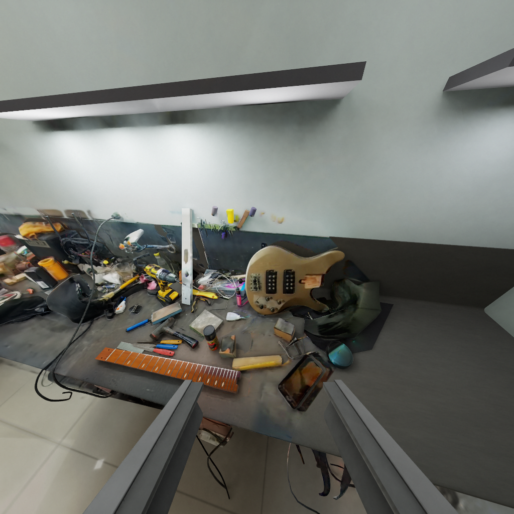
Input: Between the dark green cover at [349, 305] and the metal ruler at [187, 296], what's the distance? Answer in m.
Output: 0.774 meters
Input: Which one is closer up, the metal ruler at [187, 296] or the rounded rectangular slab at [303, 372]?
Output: The rounded rectangular slab
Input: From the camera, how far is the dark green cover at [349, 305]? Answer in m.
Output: 0.691 meters
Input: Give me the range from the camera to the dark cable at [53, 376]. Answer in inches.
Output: 22.4 inches
